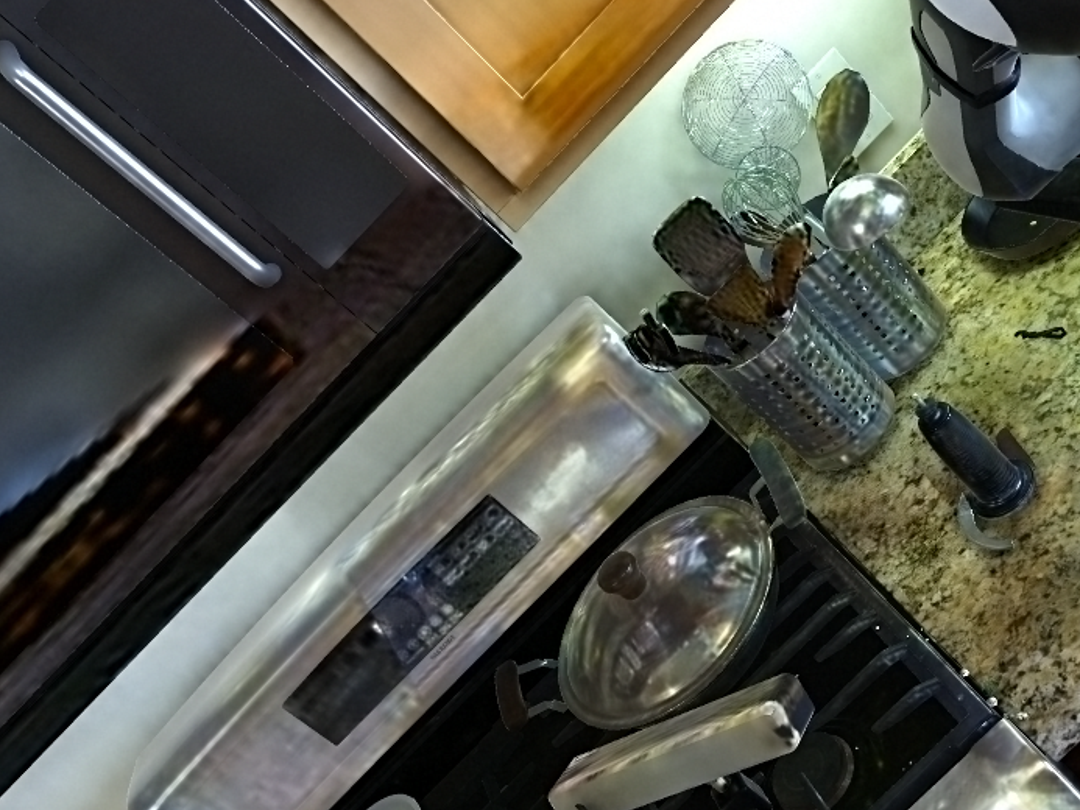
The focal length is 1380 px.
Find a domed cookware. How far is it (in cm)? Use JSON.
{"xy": [678, 602], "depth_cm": 130.7}
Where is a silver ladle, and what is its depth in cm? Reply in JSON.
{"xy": [867, 211], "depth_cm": 130.2}
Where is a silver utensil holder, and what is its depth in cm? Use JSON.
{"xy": [857, 427], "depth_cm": 143.3}
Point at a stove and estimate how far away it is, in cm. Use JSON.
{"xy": [815, 544], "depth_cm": 138.9}
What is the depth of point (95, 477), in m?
1.086
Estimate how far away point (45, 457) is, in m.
1.070
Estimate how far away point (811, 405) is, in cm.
141.2
